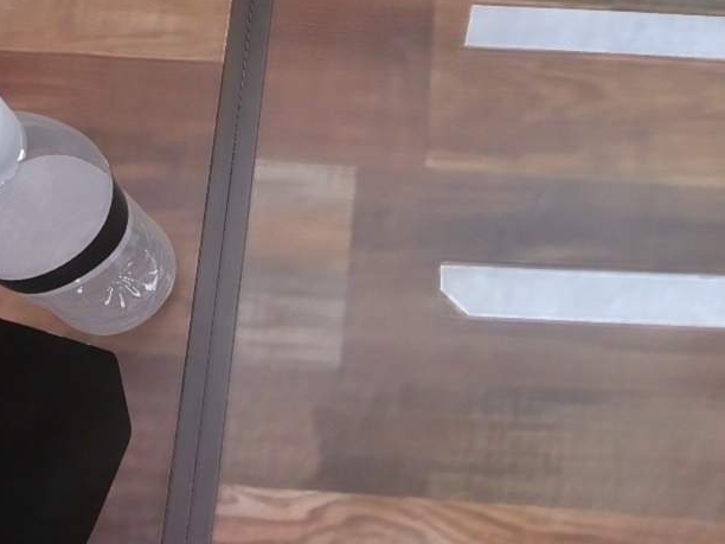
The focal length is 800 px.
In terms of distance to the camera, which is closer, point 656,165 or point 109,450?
point 109,450

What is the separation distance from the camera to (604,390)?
370mm

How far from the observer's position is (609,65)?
419 millimetres

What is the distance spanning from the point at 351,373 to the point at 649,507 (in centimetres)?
14.7

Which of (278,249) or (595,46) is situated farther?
(595,46)

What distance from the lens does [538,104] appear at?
1.359 feet

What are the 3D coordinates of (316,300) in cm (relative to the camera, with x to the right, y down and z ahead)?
(-2.2, 1.4, 38.9)

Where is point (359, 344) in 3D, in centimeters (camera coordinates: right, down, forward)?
(-0.1, 3.4, 38.1)

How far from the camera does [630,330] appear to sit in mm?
377

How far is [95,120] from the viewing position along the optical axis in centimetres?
42.3

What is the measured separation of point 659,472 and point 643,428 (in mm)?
20

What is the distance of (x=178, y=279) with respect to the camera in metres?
0.395

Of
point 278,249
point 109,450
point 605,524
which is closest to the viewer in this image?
point 109,450

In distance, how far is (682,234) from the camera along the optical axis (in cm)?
39.0

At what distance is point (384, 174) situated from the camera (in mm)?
406

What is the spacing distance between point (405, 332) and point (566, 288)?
0.265 ft

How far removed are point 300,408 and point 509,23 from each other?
0.761 feet
